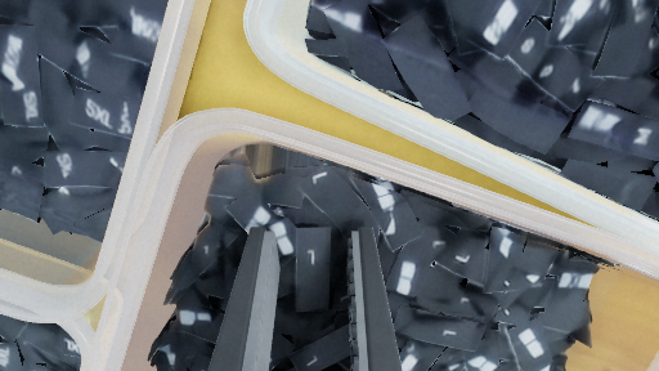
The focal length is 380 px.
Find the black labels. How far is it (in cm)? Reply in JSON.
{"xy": [545, 285], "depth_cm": 13.4}
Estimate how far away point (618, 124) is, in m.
0.113
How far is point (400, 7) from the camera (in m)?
0.102
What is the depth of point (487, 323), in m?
0.133
